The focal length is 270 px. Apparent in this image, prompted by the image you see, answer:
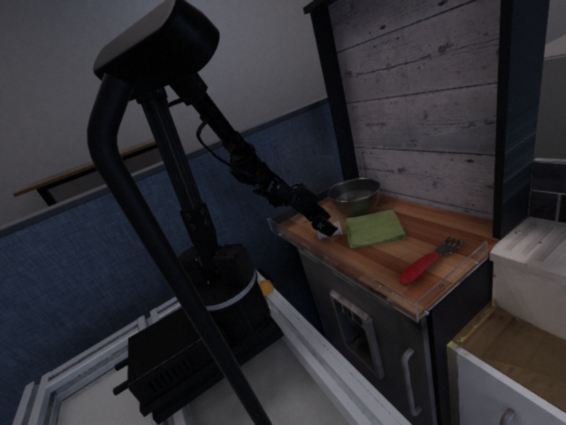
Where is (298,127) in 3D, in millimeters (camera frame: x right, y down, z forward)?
(40, -227, 738)

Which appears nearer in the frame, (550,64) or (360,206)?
(360,206)

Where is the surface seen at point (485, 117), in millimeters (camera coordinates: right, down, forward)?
(304, -142, 418)

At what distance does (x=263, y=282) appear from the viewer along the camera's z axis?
0.504m

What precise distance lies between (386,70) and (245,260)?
0.441 meters

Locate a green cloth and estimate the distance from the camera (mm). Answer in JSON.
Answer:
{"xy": [376, 222], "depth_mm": 571}

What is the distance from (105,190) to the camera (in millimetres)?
546

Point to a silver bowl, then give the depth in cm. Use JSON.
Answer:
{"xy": [348, 197], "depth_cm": 70.5}

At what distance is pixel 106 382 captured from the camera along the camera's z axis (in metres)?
0.470

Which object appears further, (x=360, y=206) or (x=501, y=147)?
(x=360, y=206)

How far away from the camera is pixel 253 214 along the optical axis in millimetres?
733

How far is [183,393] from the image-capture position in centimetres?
34.5

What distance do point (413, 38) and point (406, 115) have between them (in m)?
0.126

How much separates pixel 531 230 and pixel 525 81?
0.225 meters

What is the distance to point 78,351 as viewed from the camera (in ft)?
1.951

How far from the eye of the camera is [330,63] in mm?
592

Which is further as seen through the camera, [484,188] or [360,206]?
[360,206]

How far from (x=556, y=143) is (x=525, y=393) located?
788 mm

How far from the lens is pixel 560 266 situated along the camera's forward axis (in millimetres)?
367

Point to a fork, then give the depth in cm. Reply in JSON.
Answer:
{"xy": [428, 260], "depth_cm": 42.4}
